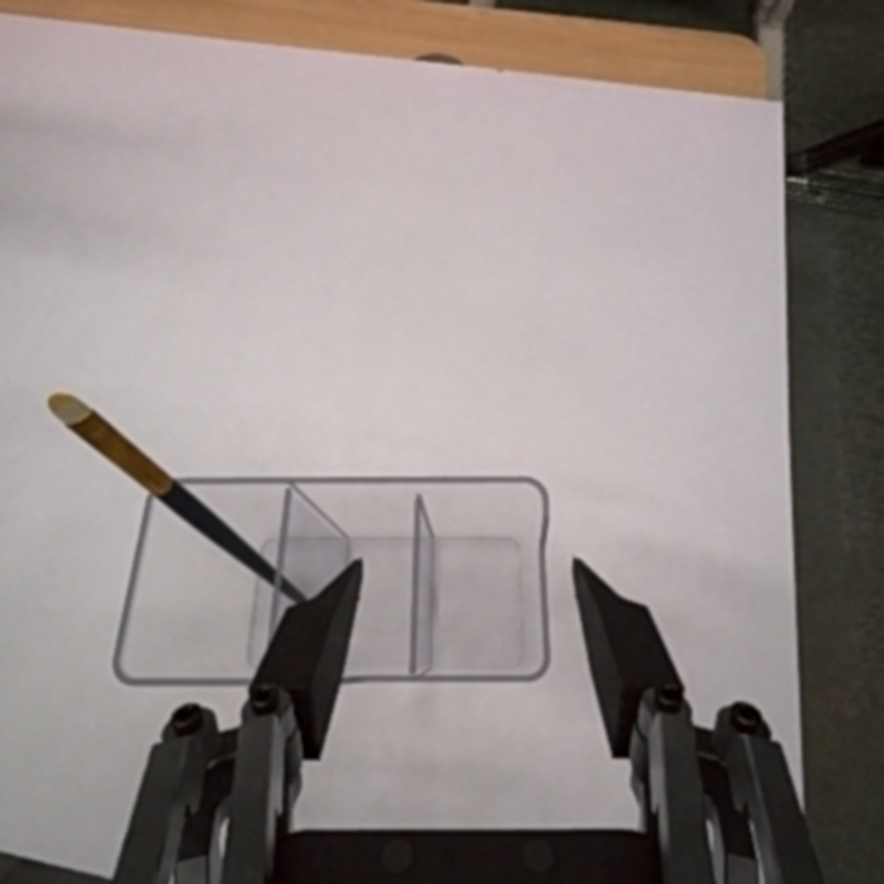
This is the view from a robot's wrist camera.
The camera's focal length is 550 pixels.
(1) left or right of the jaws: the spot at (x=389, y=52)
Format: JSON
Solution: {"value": "left"}
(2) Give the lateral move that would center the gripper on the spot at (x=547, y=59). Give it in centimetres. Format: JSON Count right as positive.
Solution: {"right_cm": 6.4}
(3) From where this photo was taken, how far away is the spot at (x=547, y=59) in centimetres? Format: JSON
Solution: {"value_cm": 42.2}
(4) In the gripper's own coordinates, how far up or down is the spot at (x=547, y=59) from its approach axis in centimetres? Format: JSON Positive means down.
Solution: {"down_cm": -22.6}
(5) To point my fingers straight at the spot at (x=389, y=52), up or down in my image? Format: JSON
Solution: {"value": "up"}
